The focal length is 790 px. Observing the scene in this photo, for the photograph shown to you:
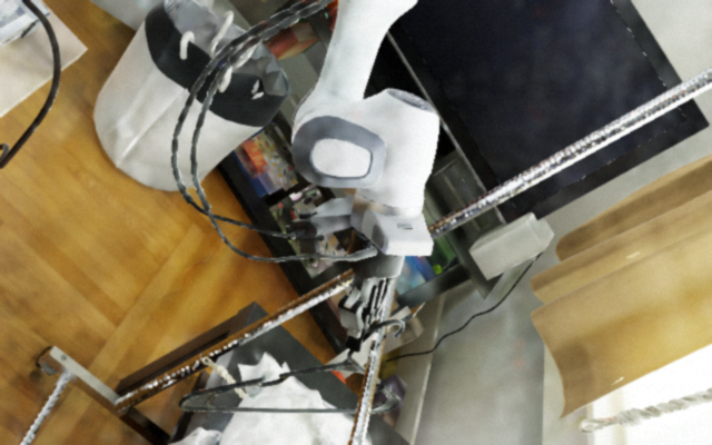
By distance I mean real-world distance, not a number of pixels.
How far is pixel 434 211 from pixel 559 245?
414 mm

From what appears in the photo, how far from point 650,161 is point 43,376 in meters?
1.968

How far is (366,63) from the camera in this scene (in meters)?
1.018

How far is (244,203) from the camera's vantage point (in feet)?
7.992

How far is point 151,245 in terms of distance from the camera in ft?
6.816

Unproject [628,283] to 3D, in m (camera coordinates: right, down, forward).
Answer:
(0.620, 0.138, 1.791)

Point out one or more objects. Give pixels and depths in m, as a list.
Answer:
- tan window curtain [640, 265]: 1.775 m
- white cord [638, 416]: 0.708 m
- metal clothes rack [75, 372]: 1.580 m
- black hanger [197, 404]: 1.057 m

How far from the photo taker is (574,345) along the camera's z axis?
74.64 inches

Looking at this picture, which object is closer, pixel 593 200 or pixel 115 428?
pixel 115 428

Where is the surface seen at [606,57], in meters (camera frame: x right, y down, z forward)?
(0.653, -0.430, 2.047)

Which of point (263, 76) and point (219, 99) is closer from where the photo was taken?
point (219, 99)

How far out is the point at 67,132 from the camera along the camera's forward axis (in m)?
2.036

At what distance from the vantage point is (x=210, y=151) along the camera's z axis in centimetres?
218.1

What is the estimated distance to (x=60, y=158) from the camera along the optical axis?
1.978 m

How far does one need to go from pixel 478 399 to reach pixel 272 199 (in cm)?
88.4

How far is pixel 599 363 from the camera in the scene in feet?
6.061

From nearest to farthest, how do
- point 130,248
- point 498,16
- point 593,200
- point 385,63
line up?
point 130,248 < point 498,16 < point 385,63 < point 593,200

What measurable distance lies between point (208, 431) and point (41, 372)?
541mm
